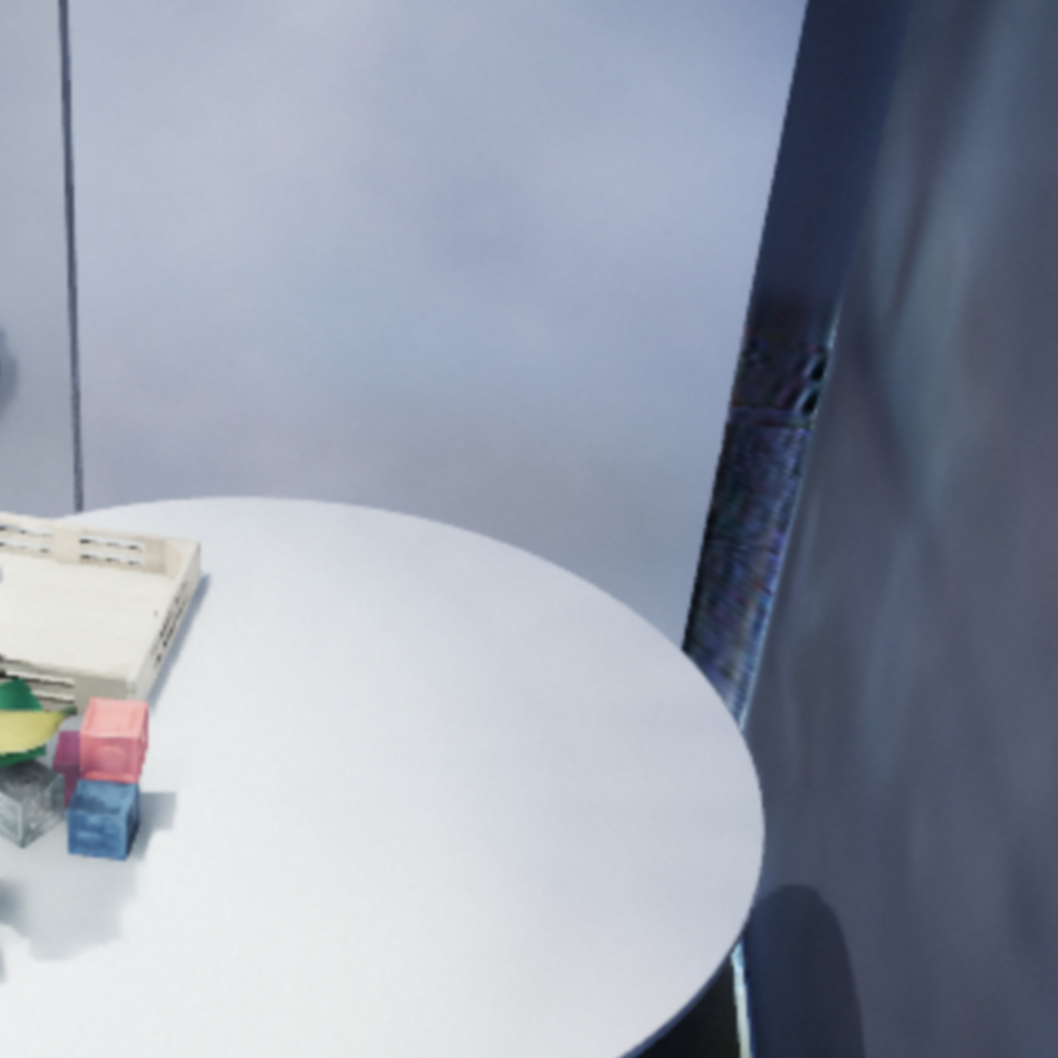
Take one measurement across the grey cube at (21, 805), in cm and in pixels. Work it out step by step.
Physical span ≈ 7.8 cm
Opposite edges: (21, 762), (21, 848)
Span in the image = 848 - 762 = 86 px
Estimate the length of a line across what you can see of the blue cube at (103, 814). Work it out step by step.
Physical span ≈ 6.8 cm
Opposite edges: (103, 781), (103, 856)
Span in the image = 856 - 781 = 75 px
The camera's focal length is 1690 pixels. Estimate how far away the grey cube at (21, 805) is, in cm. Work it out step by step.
Distance = focal length × physical span / span in the image = 1690 × 7.8 / 86 = 153.3 cm
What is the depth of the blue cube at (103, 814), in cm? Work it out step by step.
Distance = focal length × physical span / span in the image = 1690 × 6.8 / 75 = 153.2 cm
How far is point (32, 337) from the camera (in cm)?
254.3
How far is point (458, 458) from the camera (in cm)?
259.1
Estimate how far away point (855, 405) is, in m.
2.226
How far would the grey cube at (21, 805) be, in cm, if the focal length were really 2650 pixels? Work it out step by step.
Distance = focal length × physical span / span in the image = 2650 × 7.8 / 86 = 240.3 cm
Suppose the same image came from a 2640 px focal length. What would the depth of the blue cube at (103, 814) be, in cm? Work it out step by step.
Distance = focal length × physical span / span in the image = 2640 × 6.8 / 75 = 239.4 cm
